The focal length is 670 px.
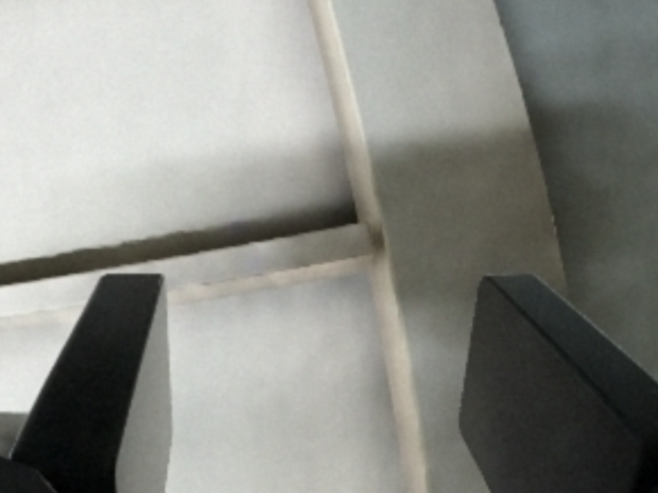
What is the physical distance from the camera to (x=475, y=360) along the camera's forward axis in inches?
3.07

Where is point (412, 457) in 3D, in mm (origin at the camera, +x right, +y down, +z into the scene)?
(18, 44, 136)

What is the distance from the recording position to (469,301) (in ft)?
0.420

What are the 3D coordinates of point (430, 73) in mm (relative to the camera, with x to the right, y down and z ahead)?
(21, -34, 131)

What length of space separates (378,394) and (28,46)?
0.391 feet

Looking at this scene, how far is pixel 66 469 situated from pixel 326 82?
0.129 meters

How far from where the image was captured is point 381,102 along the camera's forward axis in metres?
0.129

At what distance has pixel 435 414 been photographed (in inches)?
4.96

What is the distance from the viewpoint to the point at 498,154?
0.131m

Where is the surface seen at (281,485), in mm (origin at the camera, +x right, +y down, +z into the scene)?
(-10, 55, 147)

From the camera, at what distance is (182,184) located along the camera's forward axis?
150 mm

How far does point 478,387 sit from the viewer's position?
3.03 inches

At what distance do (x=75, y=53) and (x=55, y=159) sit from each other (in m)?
0.027

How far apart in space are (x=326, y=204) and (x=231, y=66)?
39 millimetres

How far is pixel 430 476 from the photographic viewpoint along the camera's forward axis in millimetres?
125

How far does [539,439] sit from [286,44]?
0.389 ft

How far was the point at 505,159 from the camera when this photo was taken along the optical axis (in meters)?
0.131
